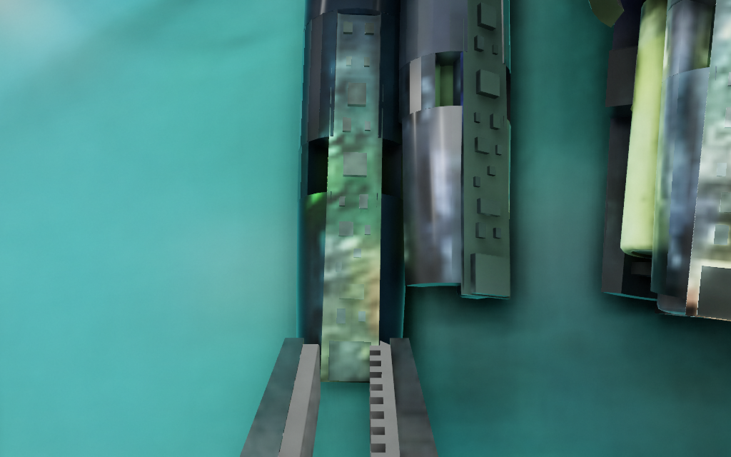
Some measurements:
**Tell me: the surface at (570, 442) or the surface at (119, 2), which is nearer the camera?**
the surface at (570, 442)

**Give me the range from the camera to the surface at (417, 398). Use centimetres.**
approx. 9.6 centimeters

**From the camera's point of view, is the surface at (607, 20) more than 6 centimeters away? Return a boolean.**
true

